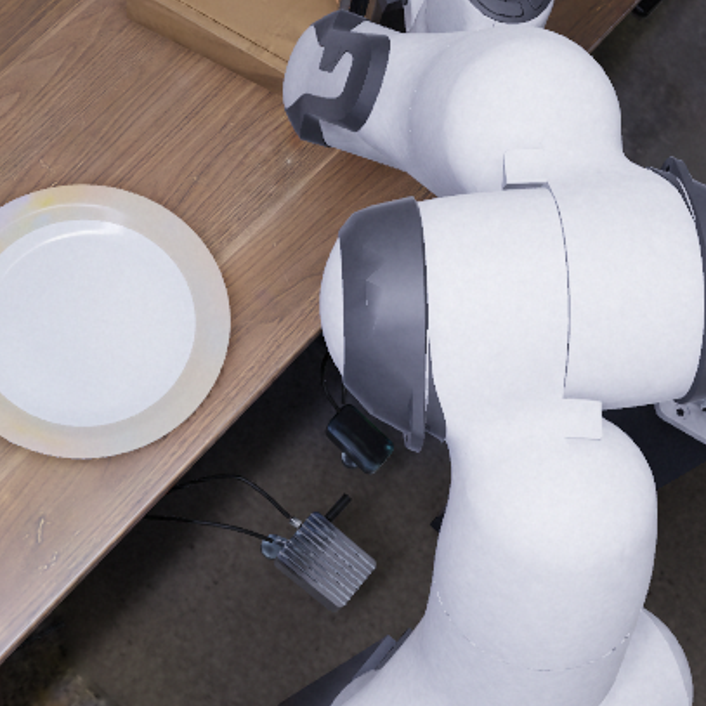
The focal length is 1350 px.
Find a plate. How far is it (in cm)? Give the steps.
Position in the image: (49, 332)
Opposite edges: (82, 184), (82, 457)
Size in pixels = 457 - 184 = 273 px
Physical size ≈ 26.1 cm
Distance from the camera = focal length · physical size / size in pixels = 1350 · 26.1 / 273 = 129.1 cm
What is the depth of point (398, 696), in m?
0.783
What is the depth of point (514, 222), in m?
0.621
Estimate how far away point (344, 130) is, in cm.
98.3
